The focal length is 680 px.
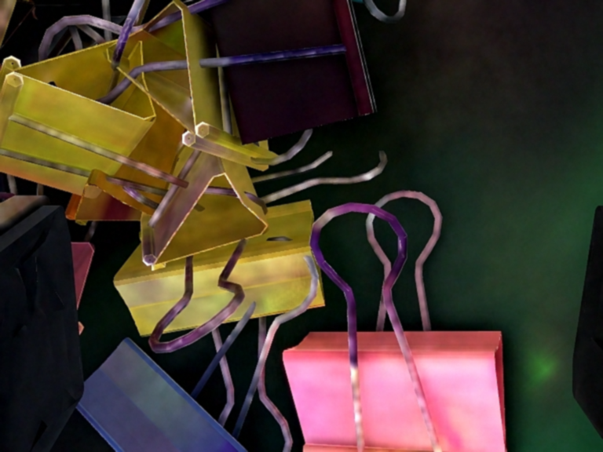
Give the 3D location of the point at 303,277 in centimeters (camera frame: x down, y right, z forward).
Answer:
(1.1, 0.0, 14.6)

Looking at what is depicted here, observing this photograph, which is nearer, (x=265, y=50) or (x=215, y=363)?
(x=265, y=50)

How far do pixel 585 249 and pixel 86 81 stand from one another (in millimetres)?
109

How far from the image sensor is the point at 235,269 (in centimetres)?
14.3

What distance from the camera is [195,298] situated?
14.9cm

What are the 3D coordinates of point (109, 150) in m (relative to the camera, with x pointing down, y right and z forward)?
(-0.015, -0.038, 0.137)

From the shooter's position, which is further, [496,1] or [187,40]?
[496,1]

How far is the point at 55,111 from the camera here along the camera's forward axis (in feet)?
0.414

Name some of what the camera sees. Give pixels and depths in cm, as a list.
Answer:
- pink clip [362,392]: 13.8 cm
- dark binder clip [281,63]: 13.0 cm
- blue clip [136,421]: 14.3 cm

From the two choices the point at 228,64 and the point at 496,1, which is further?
the point at 496,1

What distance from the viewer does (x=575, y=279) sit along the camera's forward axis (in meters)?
0.143

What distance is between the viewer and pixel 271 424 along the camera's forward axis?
159mm

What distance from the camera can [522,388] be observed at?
0.142 metres

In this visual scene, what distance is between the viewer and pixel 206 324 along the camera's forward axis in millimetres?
107

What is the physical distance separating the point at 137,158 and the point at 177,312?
0.153ft

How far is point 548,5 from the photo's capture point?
0.525ft
